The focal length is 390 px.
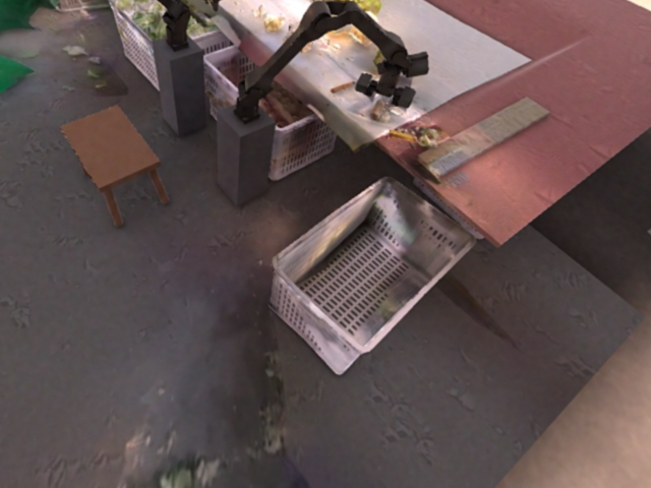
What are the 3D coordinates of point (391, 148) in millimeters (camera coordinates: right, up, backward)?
(197, 304, -1297)

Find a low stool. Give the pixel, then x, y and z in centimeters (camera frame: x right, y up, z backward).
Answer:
(117,147), at (-71.7, 33.0, -124.5)

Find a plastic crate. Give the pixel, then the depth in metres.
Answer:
(374, 244), 1.503 metres

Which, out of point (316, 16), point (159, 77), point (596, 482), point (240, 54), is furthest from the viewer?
point (240, 54)

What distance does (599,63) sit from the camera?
1.744m

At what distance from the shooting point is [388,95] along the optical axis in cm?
129.9

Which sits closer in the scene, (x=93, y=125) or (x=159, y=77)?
(x=93, y=125)

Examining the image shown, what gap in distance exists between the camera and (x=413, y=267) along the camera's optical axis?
1474mm

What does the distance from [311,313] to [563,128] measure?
1096mm

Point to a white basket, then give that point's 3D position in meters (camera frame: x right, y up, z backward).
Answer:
(137, 47), at (-0.869, 0.908, -1.676)

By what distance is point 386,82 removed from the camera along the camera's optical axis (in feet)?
4.079

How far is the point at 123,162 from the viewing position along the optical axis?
3.998 ft

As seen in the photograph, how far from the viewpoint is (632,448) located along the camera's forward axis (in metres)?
1.314

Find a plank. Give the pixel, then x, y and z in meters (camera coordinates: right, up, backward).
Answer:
[441,157], at (0.348, 0.271, -1.292)

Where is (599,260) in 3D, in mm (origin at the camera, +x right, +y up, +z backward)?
(1010, -62, -1676)

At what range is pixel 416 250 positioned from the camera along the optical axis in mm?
1430

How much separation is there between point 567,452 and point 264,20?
175.8 centimetres

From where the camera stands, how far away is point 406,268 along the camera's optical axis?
4.812ft

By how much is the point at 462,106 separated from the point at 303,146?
22.75 inches

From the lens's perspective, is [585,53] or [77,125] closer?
[77,125]

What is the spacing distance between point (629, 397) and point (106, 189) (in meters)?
1.771
